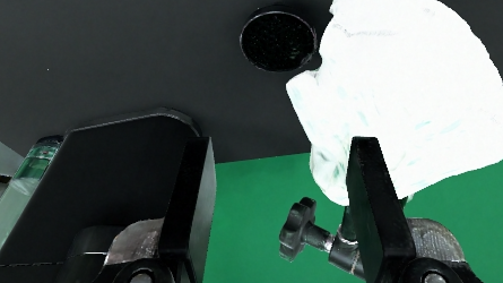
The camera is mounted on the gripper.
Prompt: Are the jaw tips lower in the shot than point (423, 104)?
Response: yes

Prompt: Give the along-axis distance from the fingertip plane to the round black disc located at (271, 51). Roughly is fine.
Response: 11 inches

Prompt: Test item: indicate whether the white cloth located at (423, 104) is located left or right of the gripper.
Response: right

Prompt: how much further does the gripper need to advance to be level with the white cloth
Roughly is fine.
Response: 4 inches

